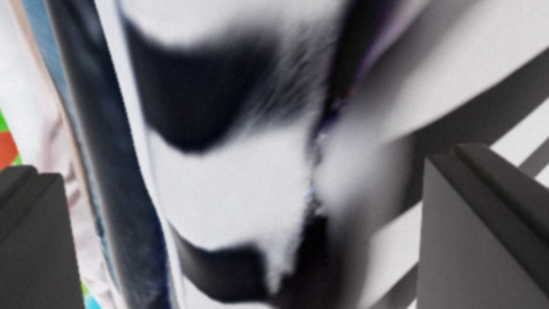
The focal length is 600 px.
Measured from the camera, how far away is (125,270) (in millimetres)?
184

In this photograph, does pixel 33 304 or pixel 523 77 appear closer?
pixel 33 304

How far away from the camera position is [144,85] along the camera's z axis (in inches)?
4.55

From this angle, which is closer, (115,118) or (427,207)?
(427,207)

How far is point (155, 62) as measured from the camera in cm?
10.6

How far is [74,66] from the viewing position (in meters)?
0.133

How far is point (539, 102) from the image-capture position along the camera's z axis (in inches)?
6.89

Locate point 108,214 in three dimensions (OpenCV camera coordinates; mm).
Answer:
(-49, 17, 172)

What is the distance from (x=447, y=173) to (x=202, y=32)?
53mm

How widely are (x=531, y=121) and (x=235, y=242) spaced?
97 millimetres

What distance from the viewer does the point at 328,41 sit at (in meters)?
0.121

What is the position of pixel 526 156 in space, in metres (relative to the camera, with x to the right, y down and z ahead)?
(0.081, 0.001, 0.199)

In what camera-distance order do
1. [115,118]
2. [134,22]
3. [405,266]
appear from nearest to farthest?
[134,22] → [115,118] → [405,266]

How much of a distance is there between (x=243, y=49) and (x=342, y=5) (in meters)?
0.022

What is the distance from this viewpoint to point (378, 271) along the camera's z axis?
16.8 centimetres

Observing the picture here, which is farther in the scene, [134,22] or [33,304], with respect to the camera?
[134,22]

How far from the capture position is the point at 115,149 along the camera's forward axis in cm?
14.6

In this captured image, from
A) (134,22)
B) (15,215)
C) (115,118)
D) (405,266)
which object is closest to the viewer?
(15,215)

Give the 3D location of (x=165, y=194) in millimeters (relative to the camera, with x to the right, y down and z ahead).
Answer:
(-25, 9, 135)

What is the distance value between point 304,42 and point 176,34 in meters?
0.029

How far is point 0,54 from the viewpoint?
0.187 metres

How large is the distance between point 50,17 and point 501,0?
9.7 centimetres

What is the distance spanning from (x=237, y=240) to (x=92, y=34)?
5.6cm
